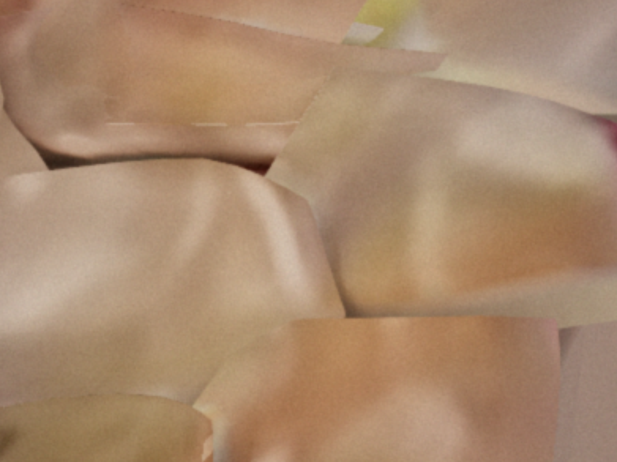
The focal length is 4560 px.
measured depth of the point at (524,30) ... 4 feet
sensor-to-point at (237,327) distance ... 4 feet
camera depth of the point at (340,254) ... 4 feet
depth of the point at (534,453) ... 4 feet
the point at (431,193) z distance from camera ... 4 feet
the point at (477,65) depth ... 4 feet
